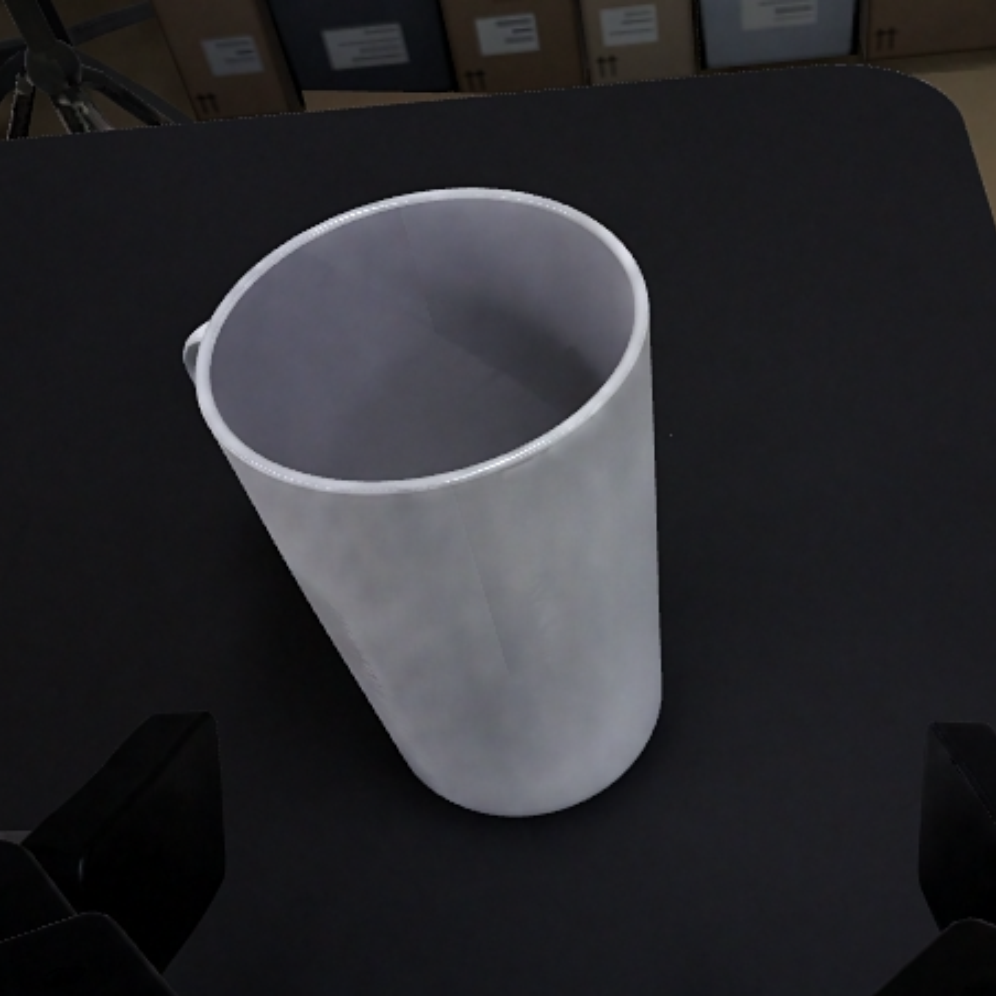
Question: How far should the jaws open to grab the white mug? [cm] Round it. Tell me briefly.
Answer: Approximately 8 cm.

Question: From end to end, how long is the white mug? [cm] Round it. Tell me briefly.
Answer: About 14 cm.

